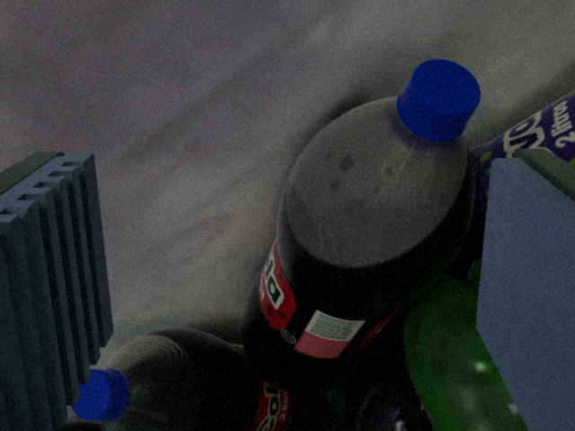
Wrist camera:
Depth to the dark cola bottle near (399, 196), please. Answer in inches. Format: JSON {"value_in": 11.3}
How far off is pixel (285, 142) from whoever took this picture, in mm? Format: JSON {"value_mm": 345}
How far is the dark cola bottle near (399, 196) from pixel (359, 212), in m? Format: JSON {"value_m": 0.020}
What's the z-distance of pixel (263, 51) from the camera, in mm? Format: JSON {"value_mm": 273}
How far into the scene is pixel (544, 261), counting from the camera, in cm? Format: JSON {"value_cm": 6.0}
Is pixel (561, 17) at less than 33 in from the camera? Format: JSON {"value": true}
